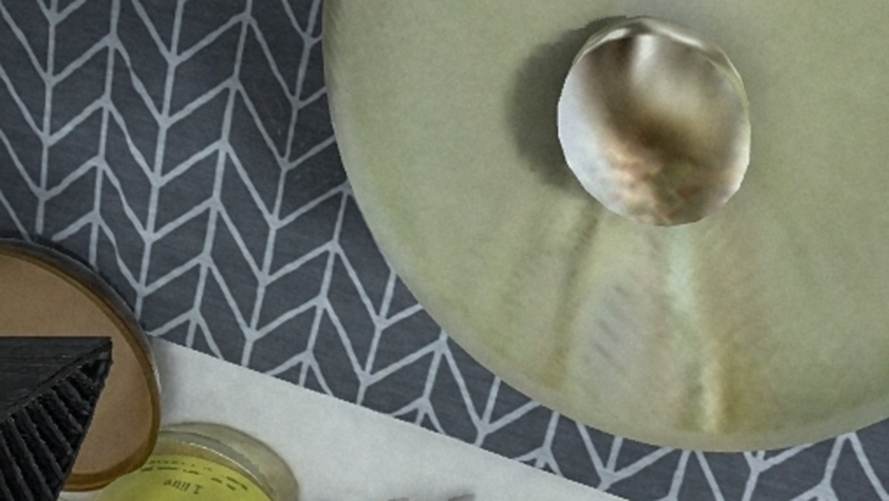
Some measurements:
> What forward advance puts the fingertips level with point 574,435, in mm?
264 millimetres.
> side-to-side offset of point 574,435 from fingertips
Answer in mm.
Right 93 millimetres.
